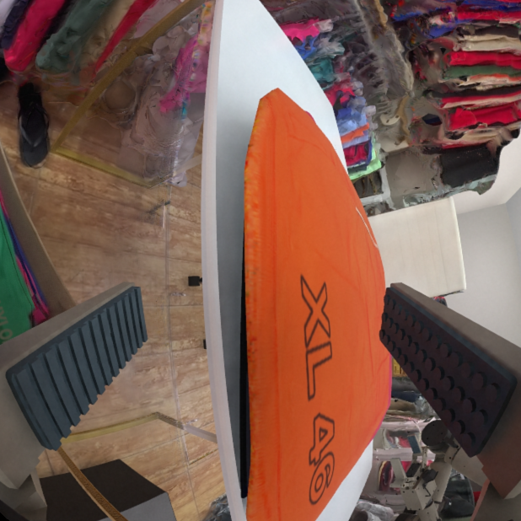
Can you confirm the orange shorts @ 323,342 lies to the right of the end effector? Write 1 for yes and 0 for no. 1
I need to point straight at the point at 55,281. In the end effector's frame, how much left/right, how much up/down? left by 35.6 centimetres / down by 8.8 centimetres
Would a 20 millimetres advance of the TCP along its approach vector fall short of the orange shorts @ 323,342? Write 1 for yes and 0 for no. 1
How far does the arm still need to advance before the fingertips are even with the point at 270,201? 2.9 centimetres
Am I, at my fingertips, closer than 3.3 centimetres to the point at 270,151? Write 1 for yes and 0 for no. 0
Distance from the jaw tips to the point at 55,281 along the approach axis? 24.8 centimetres
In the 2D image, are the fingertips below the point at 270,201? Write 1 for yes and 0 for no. 1
